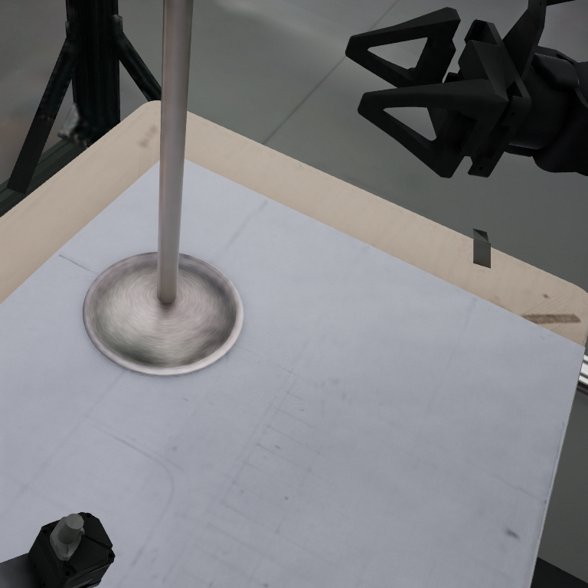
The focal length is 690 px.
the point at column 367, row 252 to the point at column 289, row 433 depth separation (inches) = 6.2
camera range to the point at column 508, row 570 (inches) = 21.2
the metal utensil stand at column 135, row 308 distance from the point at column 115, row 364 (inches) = 2.1
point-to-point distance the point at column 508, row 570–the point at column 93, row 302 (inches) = 16.5
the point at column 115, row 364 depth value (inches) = 23.6
